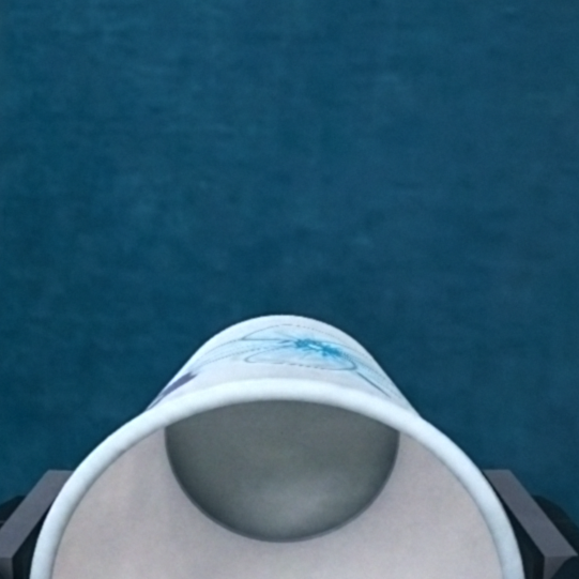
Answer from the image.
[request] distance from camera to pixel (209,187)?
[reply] 30.3cm.
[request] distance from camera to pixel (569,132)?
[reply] 29.3cm.
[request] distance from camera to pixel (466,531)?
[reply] 15.9cm.
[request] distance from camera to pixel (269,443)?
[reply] 21.0cm.
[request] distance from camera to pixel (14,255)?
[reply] 30.9cm.
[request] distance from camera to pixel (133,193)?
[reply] 30.5cm.
